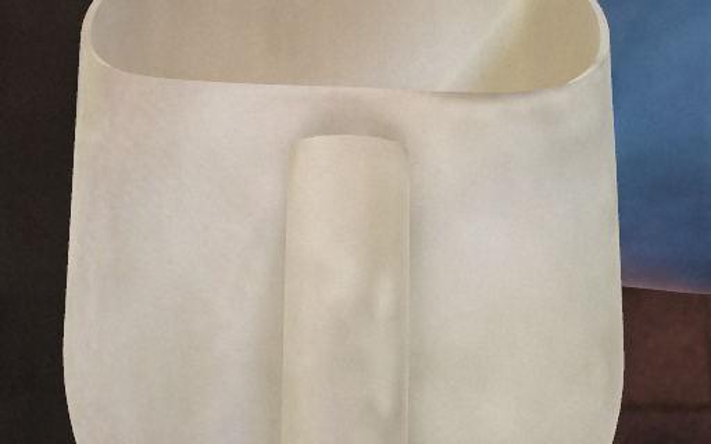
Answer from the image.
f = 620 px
Tell me the distance from the viewpoint to the spot at column 32, row 118.
A) 3 in
B) 2 in
C) 5 in
D) 9 in
Answer: D
which is nearer, the spot at column 356, row 290 or the spot at column 507, row 243
A) the spot at column 356, row 290
B) the spot at column 507, row 243
Answer: A
I'm wondering how far the spot at column 596, row 96 is from the spot at column 236, row 346.
A) 4 in
B) 6 in
Answer: A
Along the viewing direction, how far away is the spot at column 463, row 426?
A) 10 in
B) 5 in
Answer: B
